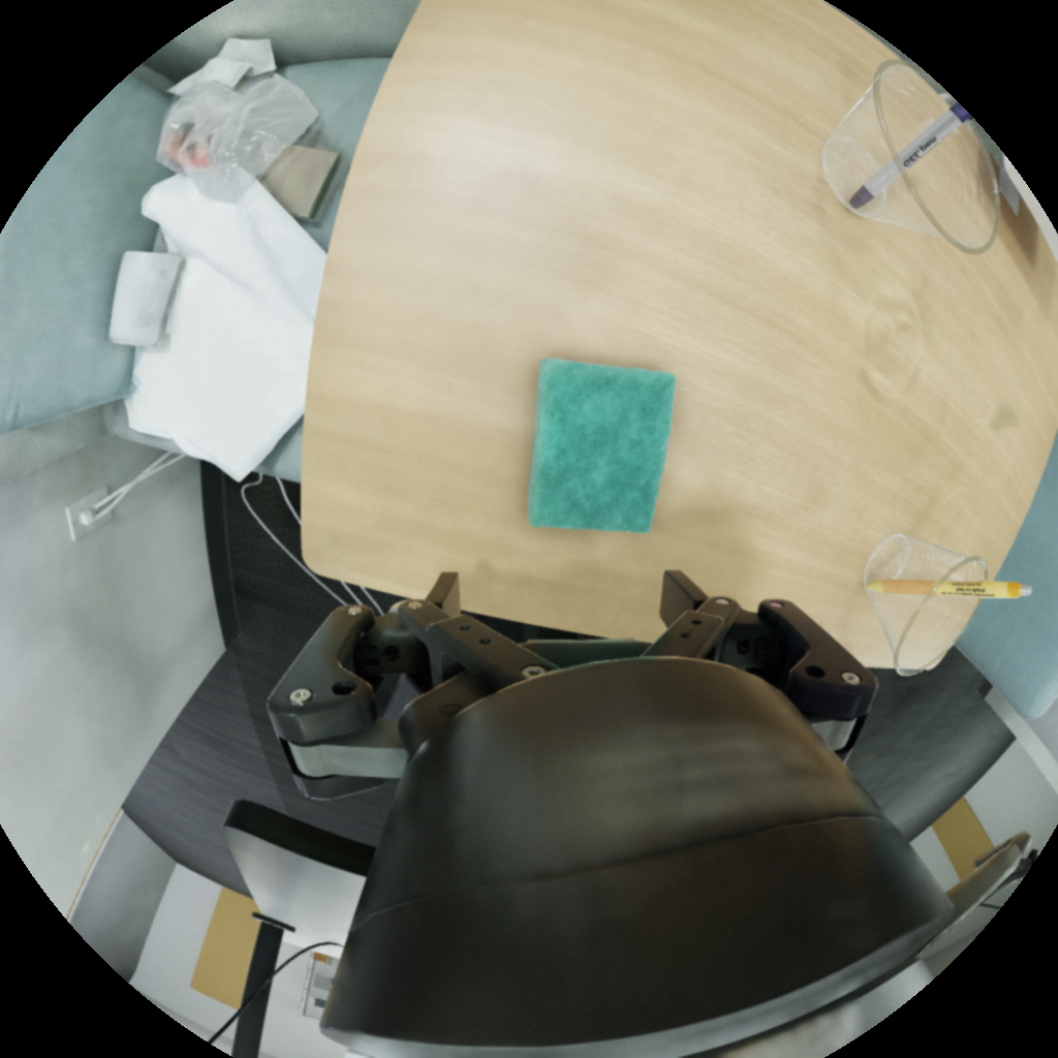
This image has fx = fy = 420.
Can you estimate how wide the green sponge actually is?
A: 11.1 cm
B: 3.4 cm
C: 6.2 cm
C
